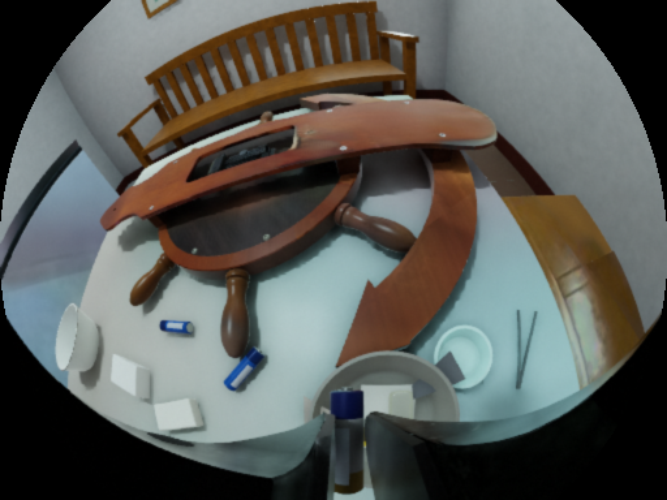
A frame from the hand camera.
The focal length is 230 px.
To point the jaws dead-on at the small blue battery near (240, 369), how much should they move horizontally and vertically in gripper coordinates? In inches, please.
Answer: Left by 3.5 inches, then down by 2.3 inches
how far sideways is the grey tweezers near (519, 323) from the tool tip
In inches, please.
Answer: Right by 6.8 inches
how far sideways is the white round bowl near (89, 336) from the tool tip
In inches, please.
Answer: Left by 15.6 inches
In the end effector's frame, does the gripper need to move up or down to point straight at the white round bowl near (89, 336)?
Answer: Down
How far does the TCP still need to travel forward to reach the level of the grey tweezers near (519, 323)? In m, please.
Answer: 0.090 metres
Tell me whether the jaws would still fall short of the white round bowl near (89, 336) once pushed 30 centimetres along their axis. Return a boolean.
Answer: False
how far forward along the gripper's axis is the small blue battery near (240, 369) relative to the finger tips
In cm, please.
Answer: 9.8 centimetres
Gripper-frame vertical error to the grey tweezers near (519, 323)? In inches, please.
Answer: Down by 0.8 inches
